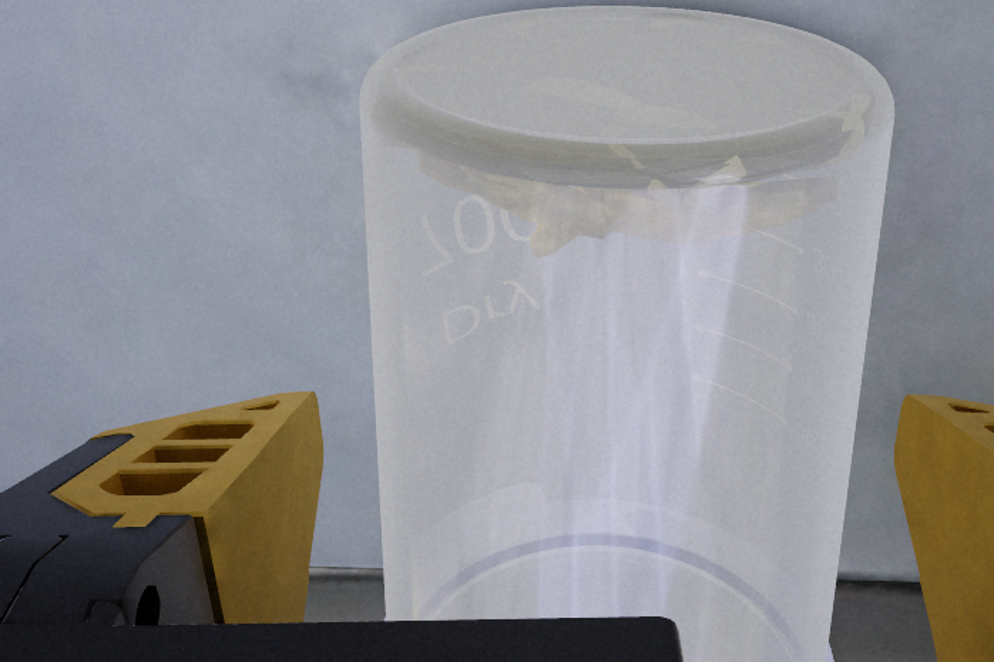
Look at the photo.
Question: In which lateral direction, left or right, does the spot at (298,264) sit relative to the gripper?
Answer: left

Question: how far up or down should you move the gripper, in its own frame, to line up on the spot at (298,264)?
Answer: down by 15 millimetres

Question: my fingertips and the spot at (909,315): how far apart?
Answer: 80 millimetres

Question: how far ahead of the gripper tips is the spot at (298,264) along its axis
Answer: 93 millimetres

